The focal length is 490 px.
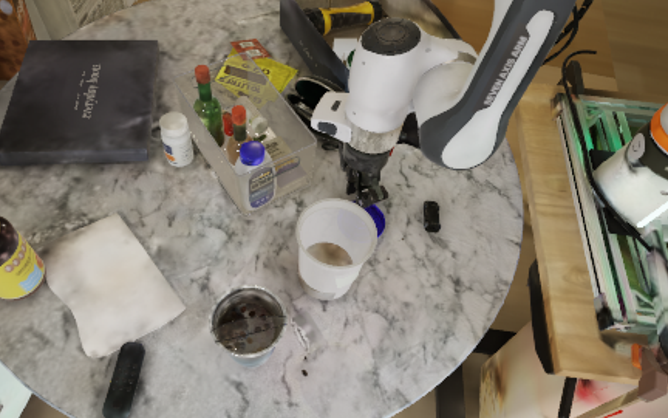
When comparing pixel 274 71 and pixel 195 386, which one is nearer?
pixel 195 386

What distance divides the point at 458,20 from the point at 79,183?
208.2 centimetres

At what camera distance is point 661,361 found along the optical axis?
2.383 feet

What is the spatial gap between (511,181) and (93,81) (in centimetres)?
84.4

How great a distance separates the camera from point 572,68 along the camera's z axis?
102.3 centimetres

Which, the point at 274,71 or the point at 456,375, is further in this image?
the point at 456,375

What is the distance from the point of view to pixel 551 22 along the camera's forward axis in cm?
48.8

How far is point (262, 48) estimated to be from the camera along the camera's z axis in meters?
1.098

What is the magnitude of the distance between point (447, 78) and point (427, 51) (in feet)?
0.132

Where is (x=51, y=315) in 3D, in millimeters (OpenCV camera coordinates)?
(-429, 161, 731)

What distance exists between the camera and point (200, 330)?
2.444 ft

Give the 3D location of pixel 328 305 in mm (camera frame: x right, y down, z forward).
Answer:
(-9, 154, 791)

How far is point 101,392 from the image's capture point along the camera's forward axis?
0.681 m

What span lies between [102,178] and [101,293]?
22.7cm

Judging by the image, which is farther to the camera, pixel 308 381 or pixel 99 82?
pixel 99 82

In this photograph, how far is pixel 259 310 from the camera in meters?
0.687

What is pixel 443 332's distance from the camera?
31.09 inches
